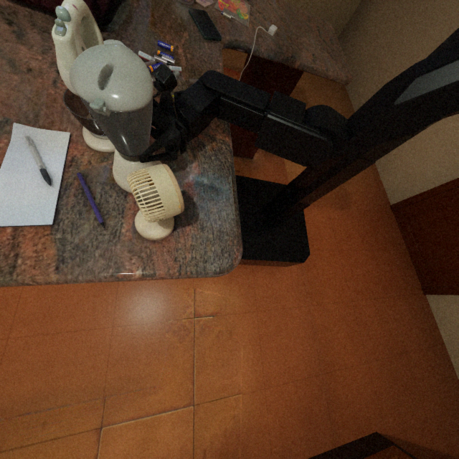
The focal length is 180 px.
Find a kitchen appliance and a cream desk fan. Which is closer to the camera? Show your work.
Kitchen appliance: pixel (109, 74), depth ≈ 22.7 cm
Cream desk fan: pixel (150, 223), depth ≈ 36.7 cm
Depths: 22.7 < 36.7
Answer: kitchen appliance
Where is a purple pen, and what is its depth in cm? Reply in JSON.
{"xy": [97, 211], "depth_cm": 36.0}
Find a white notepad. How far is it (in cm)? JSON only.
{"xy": [33, 191], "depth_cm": 34.3}
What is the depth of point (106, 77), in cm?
22.5
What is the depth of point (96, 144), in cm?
40.1
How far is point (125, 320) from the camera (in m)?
1.030
